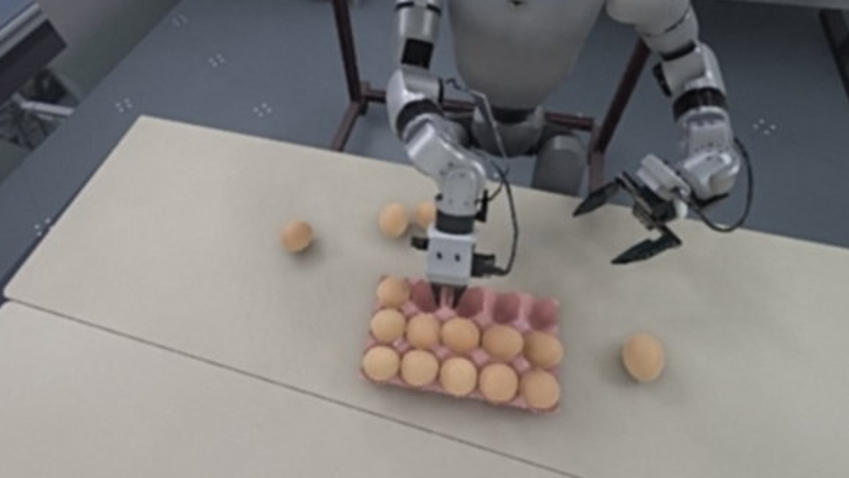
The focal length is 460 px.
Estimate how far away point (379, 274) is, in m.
0.68
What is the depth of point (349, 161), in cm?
81.5
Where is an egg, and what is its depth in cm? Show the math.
Pixel: (650, 357)
Endpoints: (642, 334), (642, 380)
Apparent size = 380 − 334 = 46 px
True size ≈ 5.2 cm
Depth = focal length × true size / apparent size = 460 × 5.2 / 46 = 52.0 cm
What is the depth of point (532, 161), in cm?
175.9
